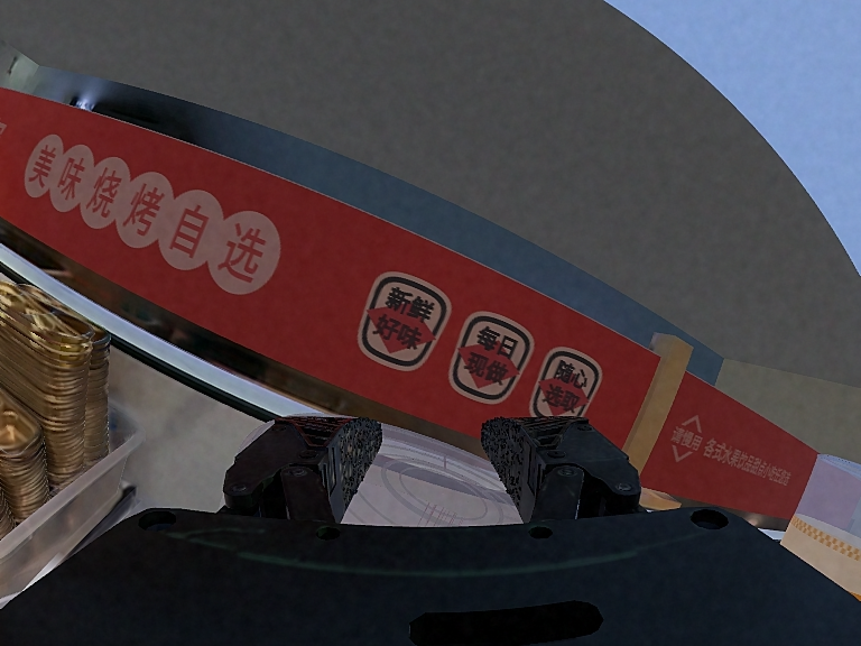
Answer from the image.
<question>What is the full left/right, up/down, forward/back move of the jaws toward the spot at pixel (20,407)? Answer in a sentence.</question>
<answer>Reaching the spot at pixel (20,407) means the fingers travel 433 mm left, 49 mm down and 74 mm forward.</answer>
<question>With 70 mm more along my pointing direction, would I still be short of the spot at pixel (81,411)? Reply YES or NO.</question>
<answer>YES</answer>
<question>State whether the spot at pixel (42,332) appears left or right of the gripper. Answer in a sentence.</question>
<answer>The lateral correction needed for the spot at pixel (42,332) is to the left.</answer>
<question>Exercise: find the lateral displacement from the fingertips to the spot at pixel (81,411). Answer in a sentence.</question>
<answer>The left-right offset of the spot at pixel (81,411) with respect to the end effector is 391 mm left.</answer>
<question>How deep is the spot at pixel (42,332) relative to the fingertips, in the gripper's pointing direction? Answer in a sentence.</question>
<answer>Along where the gripper points, the separation between its tips and the spot at pixel (42,332) is 85 mm.</answer>
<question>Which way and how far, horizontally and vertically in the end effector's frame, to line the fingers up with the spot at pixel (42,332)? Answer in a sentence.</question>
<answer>To center the spot at pixel (42,332) on the tool axis, the gripper moves 382 mm left and 30 mm up.</answer>
